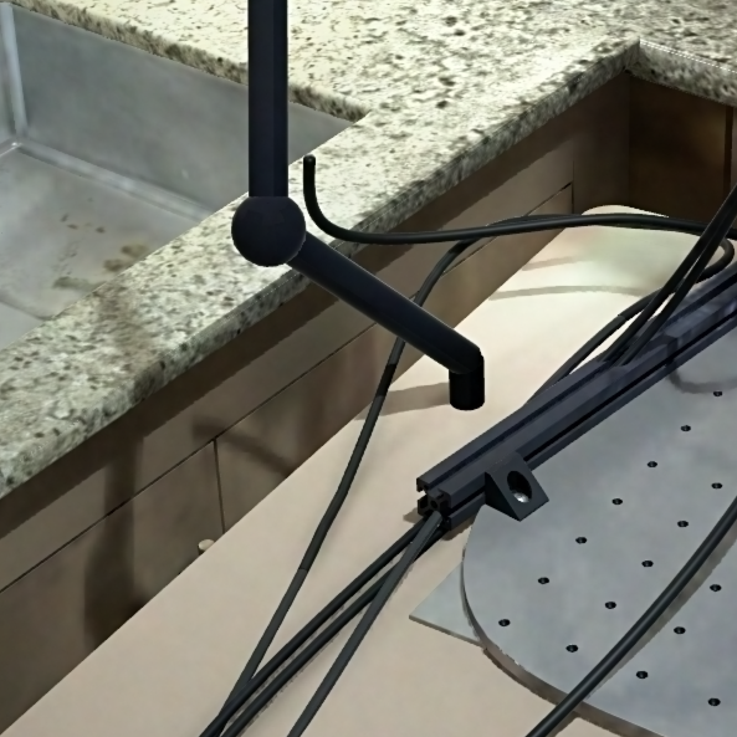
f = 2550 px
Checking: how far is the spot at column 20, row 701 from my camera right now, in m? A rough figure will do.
1.6
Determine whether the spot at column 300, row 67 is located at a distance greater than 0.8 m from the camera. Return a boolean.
True
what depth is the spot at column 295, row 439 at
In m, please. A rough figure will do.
1.7
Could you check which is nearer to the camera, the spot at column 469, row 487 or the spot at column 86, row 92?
spot at column 469, row 487
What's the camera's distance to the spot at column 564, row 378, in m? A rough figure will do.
1.5
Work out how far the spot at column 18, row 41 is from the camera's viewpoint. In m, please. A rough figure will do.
2.0
